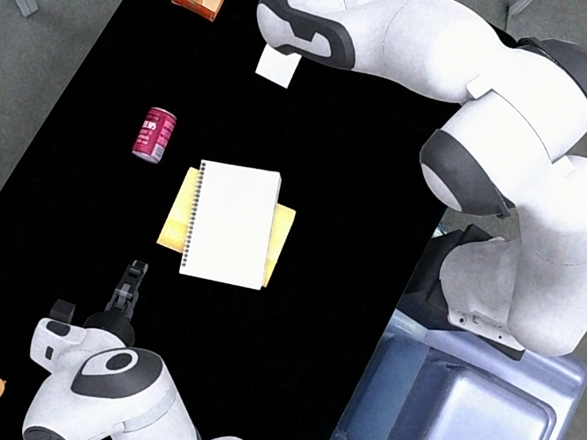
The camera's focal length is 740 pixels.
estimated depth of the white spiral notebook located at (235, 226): 1.3m
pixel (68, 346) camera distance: 1.0m
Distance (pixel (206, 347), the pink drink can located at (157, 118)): 0.4m
